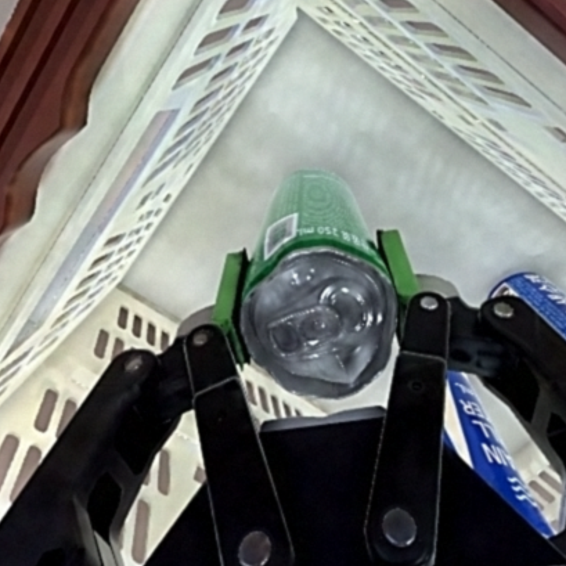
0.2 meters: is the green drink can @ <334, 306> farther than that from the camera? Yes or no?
no
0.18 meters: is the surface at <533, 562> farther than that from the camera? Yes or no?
no
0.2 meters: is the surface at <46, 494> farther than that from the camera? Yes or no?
no
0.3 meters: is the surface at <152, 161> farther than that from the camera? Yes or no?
no
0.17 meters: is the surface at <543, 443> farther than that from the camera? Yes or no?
no
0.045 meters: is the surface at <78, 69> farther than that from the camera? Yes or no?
yes
